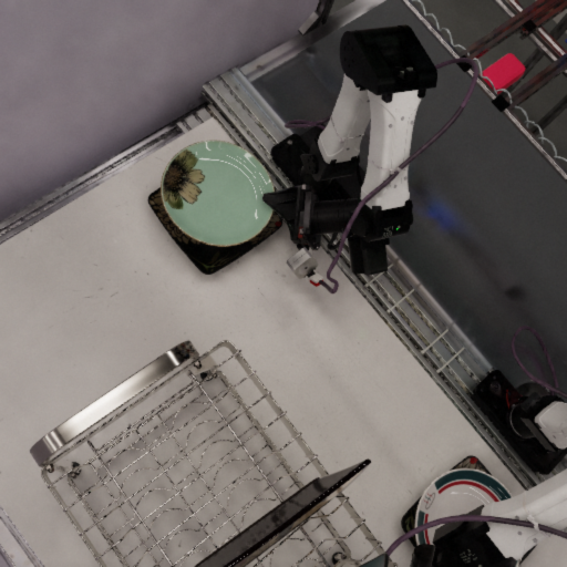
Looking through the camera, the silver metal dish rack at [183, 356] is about 0.67 meters away.
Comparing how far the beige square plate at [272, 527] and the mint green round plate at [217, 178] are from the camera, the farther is the mint green round plate.
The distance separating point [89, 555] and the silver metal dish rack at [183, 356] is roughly 0.49 meters.
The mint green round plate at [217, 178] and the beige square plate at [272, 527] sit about 0.72 meters from each other.
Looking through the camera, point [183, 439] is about 1.04 meters away.
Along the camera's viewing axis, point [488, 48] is 1.46 meters out.
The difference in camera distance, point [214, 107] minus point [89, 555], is 0.30 meters.
